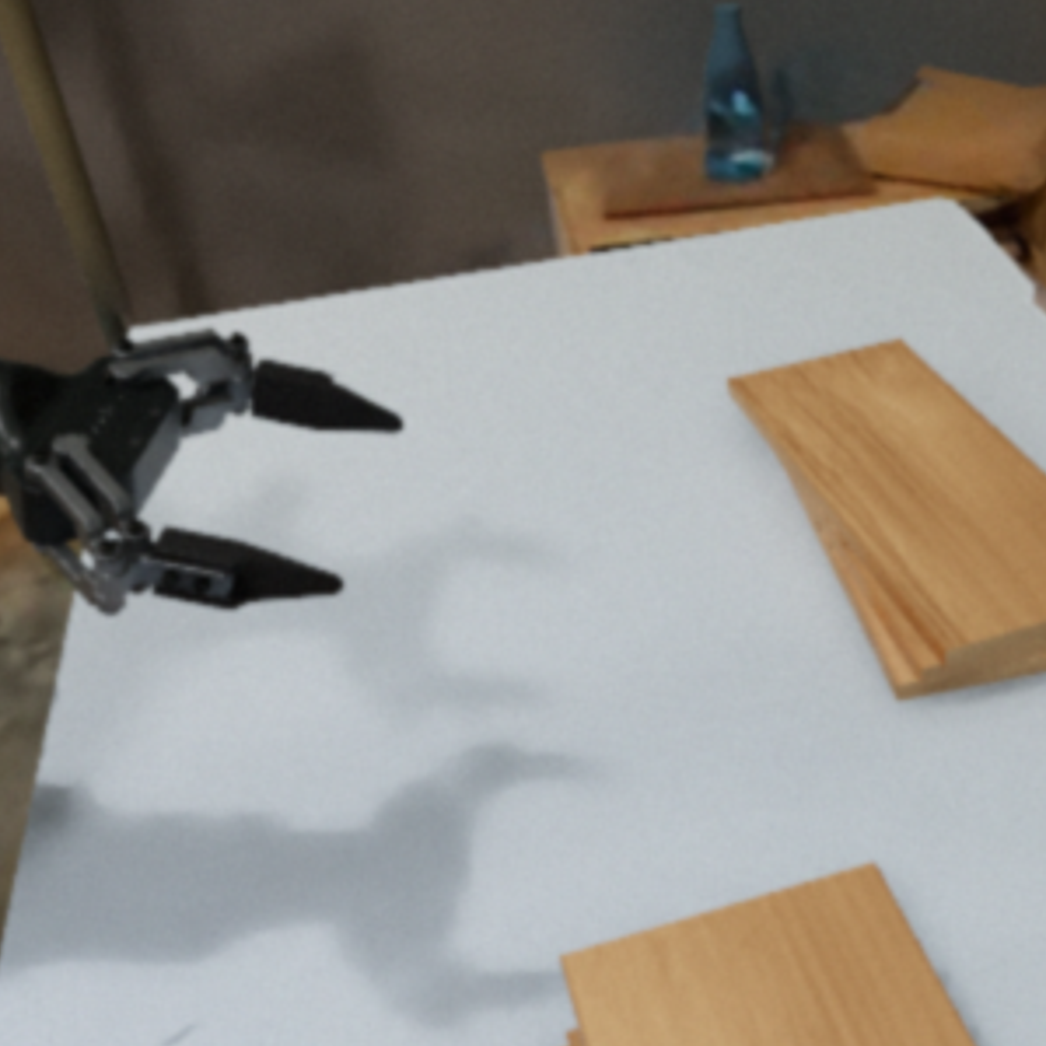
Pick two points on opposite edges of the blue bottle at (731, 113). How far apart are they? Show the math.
True size ≈ 29.5 cm
Edge pixels: (724, 3), (736, 184)
Size in pixels = sqrt((736 - 724)^2 + (184 - 3)^2) = 181 px
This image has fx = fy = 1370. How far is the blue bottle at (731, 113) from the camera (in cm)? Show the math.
Distance = focal length * true size / size in pixels = 1370 * 29.5 / 181 = 223.3 cm
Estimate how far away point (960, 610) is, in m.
0.692
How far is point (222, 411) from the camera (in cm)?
54.8
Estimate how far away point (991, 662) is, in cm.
68.7
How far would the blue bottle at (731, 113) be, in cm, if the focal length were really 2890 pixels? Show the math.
Distance = focal length * true size / size in pixels = 2890 * 29.5 / 181 = 471.0 cm
